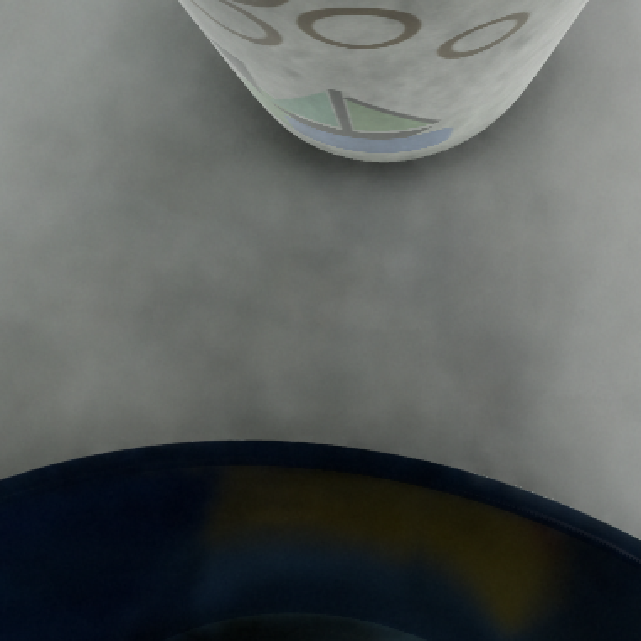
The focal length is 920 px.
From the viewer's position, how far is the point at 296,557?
12.8 centimetres

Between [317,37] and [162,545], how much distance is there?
0.067 m

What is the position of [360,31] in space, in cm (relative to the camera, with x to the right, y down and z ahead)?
(0.4, -3.0, 10.0)

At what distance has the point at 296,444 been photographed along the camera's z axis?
0.323ft

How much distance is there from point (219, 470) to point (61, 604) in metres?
0.047

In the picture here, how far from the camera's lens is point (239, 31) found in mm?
111

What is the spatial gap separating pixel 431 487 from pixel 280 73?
2.32 inches

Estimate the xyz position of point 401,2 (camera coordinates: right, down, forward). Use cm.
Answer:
(0.8, -3.0, 9.2)

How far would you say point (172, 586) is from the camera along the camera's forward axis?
0.447ft

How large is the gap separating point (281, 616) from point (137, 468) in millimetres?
67

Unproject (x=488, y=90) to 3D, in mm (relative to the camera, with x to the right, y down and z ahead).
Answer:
(24, -32, 136)

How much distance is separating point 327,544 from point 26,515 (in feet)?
0.130

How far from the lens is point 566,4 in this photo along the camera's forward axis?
113 mm

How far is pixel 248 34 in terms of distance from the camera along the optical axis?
0.363 ft

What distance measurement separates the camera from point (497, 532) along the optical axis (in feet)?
0.336

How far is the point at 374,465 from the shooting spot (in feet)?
0.320

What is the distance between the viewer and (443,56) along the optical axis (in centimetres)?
11.1
